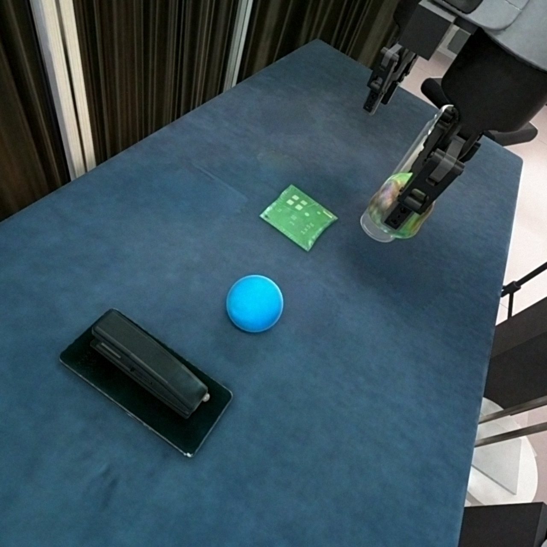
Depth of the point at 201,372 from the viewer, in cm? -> 37.8 cm
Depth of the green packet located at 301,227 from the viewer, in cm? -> 53.9 cm
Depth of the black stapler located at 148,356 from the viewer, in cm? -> 31.5 cm
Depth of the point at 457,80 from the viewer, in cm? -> 27.3 cm
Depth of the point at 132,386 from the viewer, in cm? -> 35.2 cm
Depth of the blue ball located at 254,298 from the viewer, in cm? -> 38.3 cm
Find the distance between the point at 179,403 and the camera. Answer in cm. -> 32.2 cm
